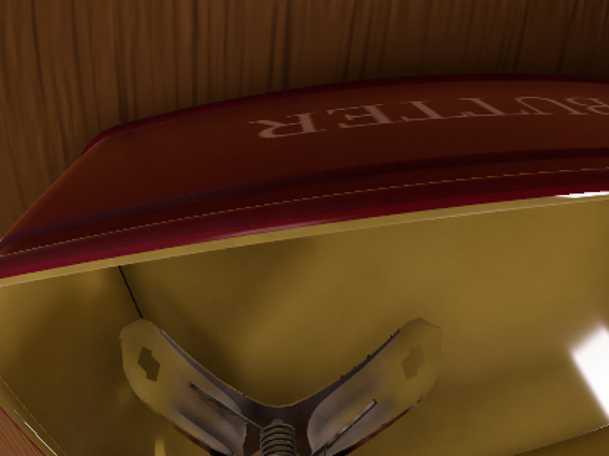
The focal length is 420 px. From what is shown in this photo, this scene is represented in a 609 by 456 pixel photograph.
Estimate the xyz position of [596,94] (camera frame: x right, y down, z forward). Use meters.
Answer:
(0.062, -0.030, 0.072)

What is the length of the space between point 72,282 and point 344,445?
2.96 inches

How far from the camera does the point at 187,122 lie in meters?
0.08

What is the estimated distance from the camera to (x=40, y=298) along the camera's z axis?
6.3 cm

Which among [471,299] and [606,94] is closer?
[606,94]

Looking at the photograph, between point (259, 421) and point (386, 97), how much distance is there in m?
0.10

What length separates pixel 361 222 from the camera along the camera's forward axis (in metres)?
0.04

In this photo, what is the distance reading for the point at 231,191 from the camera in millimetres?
45

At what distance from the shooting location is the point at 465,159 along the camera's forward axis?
0.150 ft

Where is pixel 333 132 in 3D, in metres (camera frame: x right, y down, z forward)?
(0.004, -0.013, 0.057)

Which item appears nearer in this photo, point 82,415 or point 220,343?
point 82,415

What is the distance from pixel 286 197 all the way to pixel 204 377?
78 millimetres

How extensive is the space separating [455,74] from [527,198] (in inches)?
2.22

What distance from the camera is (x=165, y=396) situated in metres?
0.09

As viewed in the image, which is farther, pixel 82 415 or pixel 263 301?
pixel 263 301

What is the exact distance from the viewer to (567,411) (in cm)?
15.5

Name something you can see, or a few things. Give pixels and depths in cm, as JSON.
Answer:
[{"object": "silver metal clip", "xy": [330, 424], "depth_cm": 10.4}]

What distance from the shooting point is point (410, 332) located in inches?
3.85
